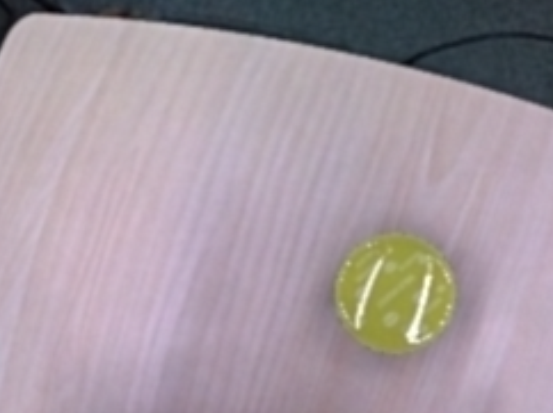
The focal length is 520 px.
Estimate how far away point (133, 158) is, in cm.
29.2
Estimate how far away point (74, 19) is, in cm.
31.2
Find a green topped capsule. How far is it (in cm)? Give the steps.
Location: (373, 297)
Opposite edges: (334, 293), (457, 293)
Size in the image = 457 − 334 = 123 px
Actual size ≈ 5.4 cm
Depth = focal length × actual size / size in the image = 520 × 5.4 / 123 = 22.8 cm
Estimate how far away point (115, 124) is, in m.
0.30
